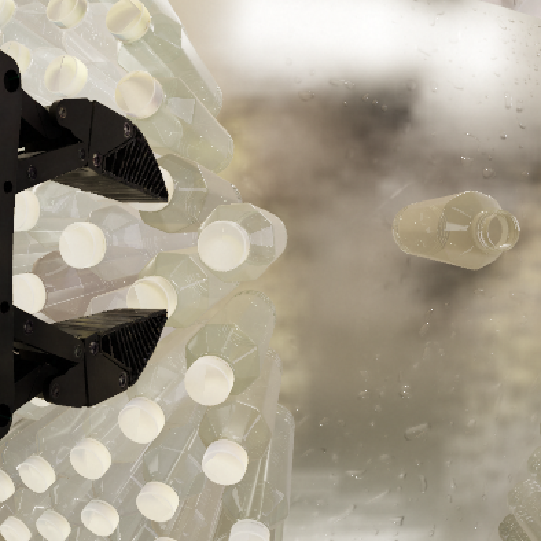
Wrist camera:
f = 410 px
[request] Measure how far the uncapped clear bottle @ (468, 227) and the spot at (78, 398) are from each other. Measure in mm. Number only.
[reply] 244
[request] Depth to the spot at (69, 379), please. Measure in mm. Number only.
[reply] 115
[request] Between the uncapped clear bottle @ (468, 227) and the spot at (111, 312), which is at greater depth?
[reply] uncapped clear bottle @ (468, 227)
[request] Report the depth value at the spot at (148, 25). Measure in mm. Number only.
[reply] 239
